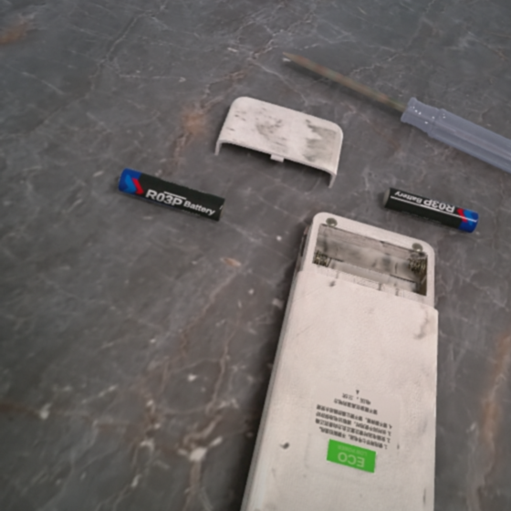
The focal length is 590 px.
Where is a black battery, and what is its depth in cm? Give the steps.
Position in the image: (163, 192)
Edges: (119, 178), (224, 210)
Size in pixels = √((224 - 119)² + (210 - 178)²) = 110 px
Actual size ≈ 4.3 cm
Depth = focal length · actual size / size in pixels = 590 · 4.3 / 110 = 23.1 cm
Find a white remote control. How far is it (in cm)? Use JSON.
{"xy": [319, 466], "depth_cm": 17.3}
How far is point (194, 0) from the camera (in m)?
0.341
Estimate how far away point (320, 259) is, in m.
0.235
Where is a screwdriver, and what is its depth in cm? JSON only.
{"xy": [483, 138], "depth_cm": 29.8}
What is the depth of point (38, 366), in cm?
19.0
